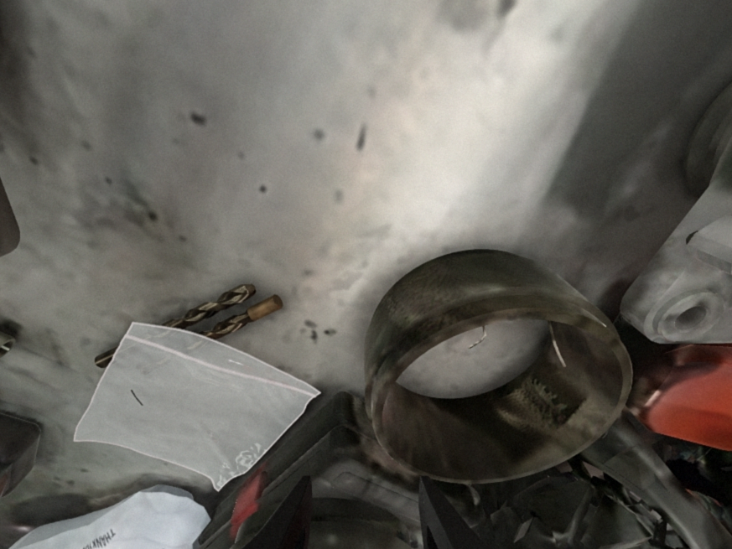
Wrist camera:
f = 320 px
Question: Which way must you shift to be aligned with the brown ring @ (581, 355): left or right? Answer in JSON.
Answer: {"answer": "right"}

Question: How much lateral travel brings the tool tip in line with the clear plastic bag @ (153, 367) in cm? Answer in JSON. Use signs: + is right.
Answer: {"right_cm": -11.9}

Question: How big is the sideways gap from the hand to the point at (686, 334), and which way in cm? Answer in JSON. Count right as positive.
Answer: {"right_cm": 10.8}

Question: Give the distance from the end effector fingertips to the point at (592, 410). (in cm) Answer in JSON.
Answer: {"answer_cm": 11.6}

